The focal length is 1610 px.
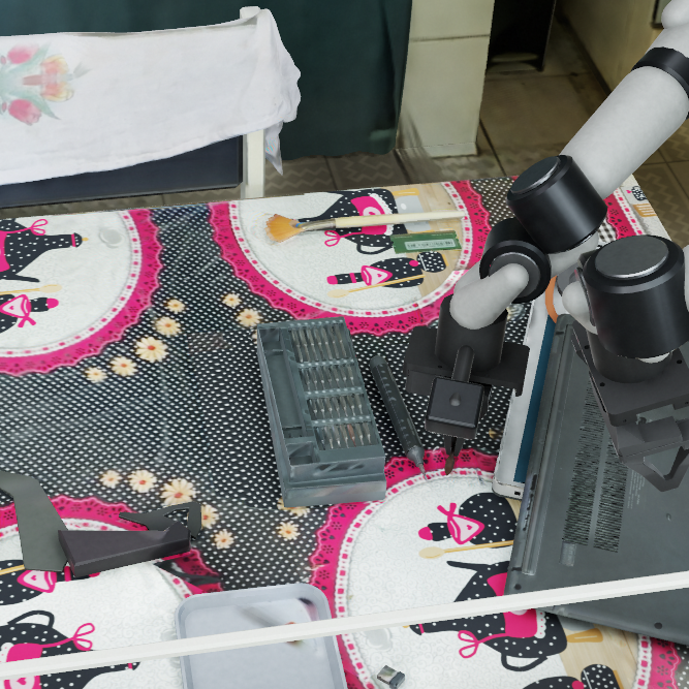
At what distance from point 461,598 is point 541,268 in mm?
277

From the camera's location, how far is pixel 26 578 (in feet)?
4.343

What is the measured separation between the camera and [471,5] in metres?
2.870

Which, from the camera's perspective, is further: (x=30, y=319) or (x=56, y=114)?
(x=56, y=114)

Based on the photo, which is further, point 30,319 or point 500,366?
point 30,319

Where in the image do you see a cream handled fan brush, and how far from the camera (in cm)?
[282,230], 166.1 cm

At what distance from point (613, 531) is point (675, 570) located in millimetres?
59

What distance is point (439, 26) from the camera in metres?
2.885

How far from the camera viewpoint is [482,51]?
294.3 centimetres

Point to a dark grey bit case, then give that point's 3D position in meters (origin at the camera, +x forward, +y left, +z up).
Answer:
(373, 482), at (1.390, -0.024, -0.117)

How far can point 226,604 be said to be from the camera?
131.2 centimetres

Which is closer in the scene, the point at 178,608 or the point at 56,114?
the point at 178,608

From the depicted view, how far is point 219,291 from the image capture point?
1.597 meters

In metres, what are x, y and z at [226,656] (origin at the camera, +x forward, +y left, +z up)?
(1.277, 0.092, -0.243)

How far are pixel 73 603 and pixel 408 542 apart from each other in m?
0.283

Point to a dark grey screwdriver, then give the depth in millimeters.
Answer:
(404,426), 1451 millimeters

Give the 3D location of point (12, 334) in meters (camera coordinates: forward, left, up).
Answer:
(1.536, 0.318, 0.010)

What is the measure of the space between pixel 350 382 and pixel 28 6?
1455 mm

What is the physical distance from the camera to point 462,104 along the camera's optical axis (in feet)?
9.898

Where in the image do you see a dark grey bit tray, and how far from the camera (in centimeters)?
[323, 390], 143.8 centimeters

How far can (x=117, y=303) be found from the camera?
1.577m
